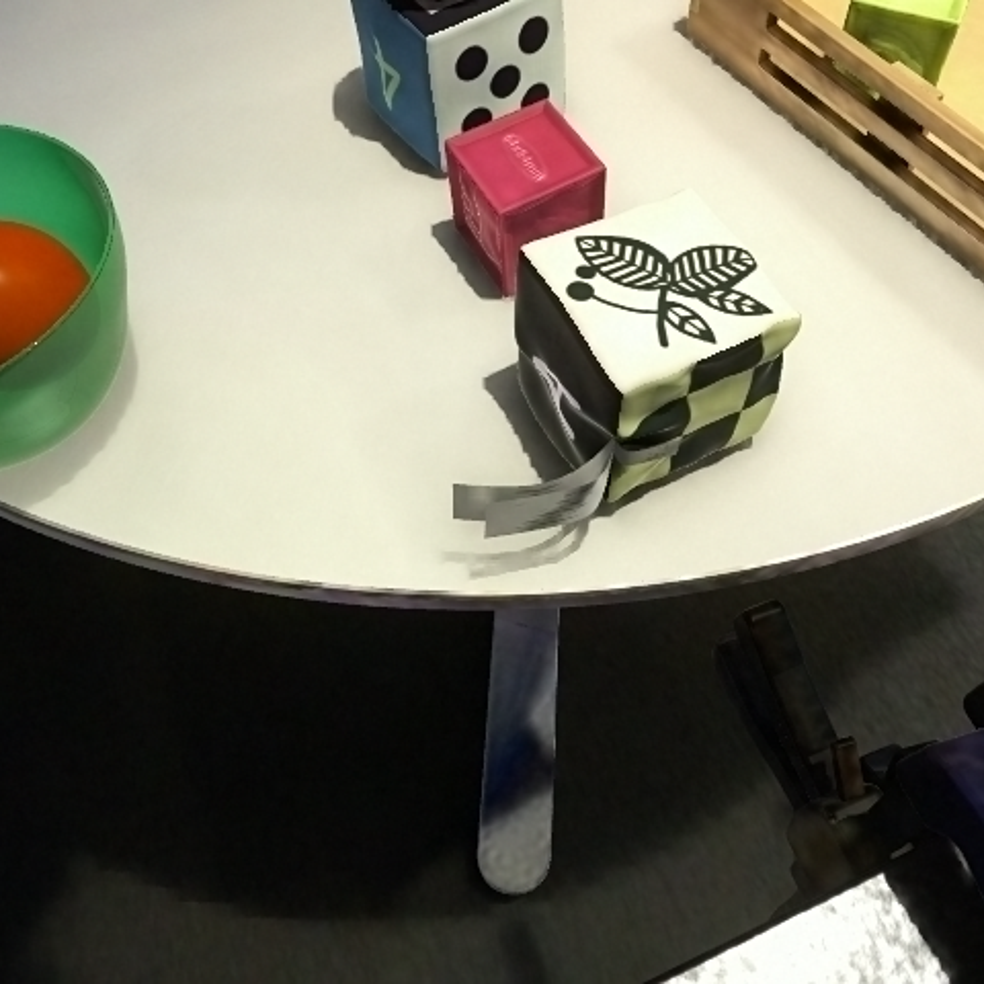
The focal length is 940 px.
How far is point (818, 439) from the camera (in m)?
0.399
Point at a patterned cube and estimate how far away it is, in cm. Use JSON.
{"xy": [638, 324], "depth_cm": 32.6}
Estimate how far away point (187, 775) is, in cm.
107.1
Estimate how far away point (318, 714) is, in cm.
110.6
